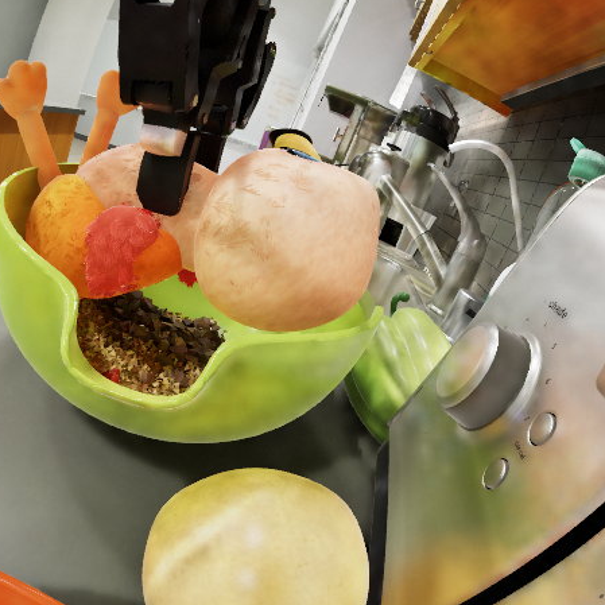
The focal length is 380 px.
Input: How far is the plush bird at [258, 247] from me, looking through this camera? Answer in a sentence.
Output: The picture puts the plush bird at [258, 247] at a depth of 13cm.
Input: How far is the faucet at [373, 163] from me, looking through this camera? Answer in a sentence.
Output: The picture puts the faucet at [373, 163] at a depth of 60cm.
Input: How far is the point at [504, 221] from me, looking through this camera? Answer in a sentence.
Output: The picture puts the point at [504, 221] at a depth of 72cm.
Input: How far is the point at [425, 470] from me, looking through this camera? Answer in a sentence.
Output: The picture puts the point at [425, 470] at a depth of 12cm.
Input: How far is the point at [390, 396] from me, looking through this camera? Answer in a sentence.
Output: The picture puts the point at [390, 396] at a depth of 20cm.
